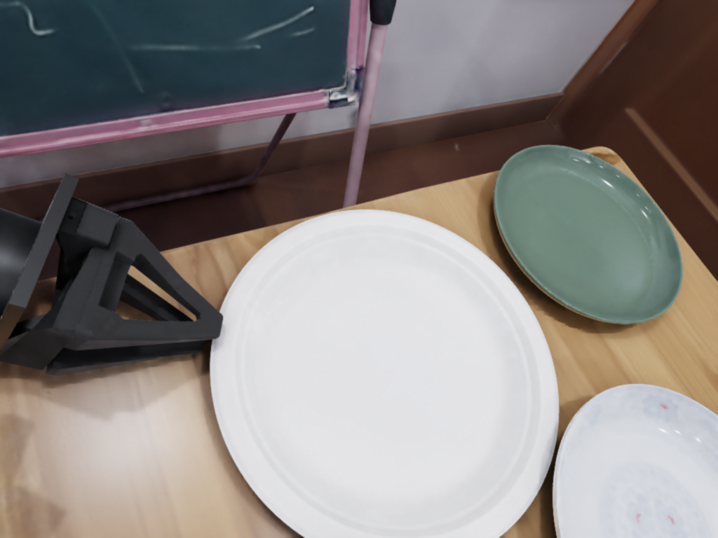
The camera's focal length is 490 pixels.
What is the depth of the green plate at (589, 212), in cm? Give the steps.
Actual size ≈ 18.1 cm
Edges: (509, 158), (664, 312)
Size in the image = √((664 - 509)² + (312 - 158)²) = 218 px
Depth = focal length × actual size / size in the image = 490 × 18.1 / 218 = 40.7 cm
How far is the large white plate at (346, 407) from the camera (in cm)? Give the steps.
Actual size ≈ 23.0 cm
Edges: (209, 373), (555, 373)
Size in the image = 555 - 209 = 346 px
Depth = focal length × actual size / size in the image = 490 × 23.0 / 346 = 32.6 cm
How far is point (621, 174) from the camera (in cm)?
46.8
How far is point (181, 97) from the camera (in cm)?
54.3
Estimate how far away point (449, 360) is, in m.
0.348
